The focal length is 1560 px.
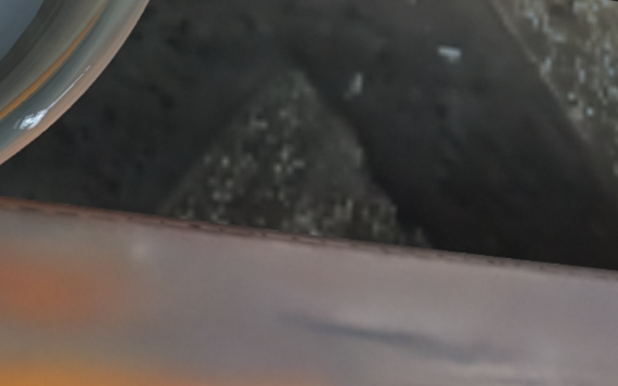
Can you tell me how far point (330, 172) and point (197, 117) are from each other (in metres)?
0.10

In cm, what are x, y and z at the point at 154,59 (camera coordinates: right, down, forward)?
(-9.9, -8.7, 102.1)

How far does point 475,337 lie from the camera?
0.953ft

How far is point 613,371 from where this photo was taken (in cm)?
29.9

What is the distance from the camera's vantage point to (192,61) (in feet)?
3.38

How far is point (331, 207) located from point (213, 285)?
777 millimetres

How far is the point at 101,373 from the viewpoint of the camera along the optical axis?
0.27 m

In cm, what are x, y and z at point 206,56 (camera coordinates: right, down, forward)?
(-6.7, -8.9, 103.2)

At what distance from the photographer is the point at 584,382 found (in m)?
0.30

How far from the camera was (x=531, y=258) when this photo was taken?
3.599 feet

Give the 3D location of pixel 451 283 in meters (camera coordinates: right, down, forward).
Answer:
(0.026, 0.017, 0.290)

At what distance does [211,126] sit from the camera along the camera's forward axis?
1.03 meters

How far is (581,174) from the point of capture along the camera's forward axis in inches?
43.95

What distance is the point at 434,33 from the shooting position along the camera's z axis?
108.8cm
